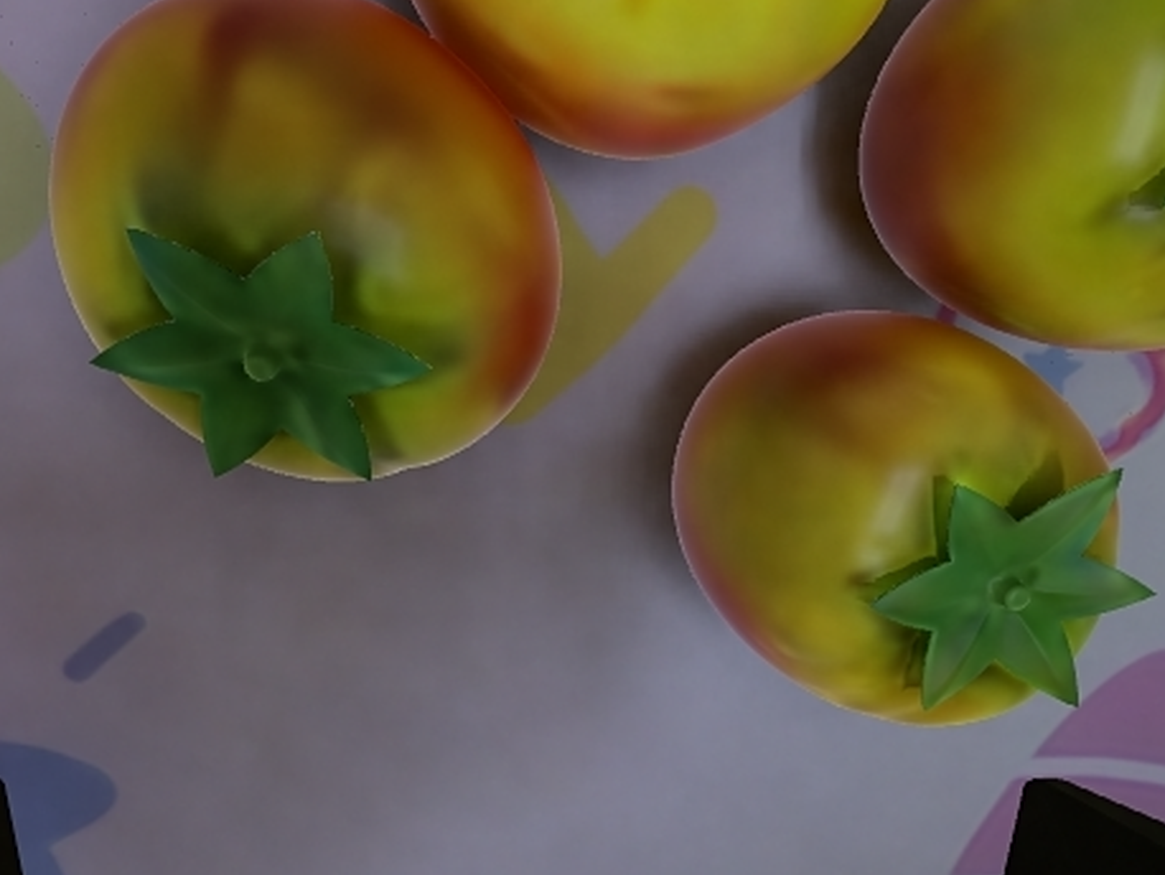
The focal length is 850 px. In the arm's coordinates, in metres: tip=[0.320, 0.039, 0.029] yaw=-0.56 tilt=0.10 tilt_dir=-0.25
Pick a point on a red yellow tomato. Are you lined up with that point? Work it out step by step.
Red yellow tomato: pixel (909, 583)
Going straight down, the gripper lands at: (448, 471)
Error right in the image: about 0.064 m
Error up in the image: about 0.002 m
Image right, in the arm's axes = (cos(yaw), sin(yaw)) = (cos(-0.56), sin(-0.56)) = (0.847, -0.531)
Image up, in the arm's axes = (-sin(yaw), cos(yaw)) = (0.531, 0.847)
Move = error right * image right + error up * image up = 0.064 * (0.847, -0.531) + 0.002 * (0.531, 0.847) = (0.055, -0.032) m
Goal = tip + move = (0.320, 0.039) + (0.055, -0.032) = (0.375, 0.007) m
Length of the move = sqrt(0.055^2 + (-0.032)^2) = 0.064 m
Lined up (within 0.02 m)? 0.064 >= 0.02, so no
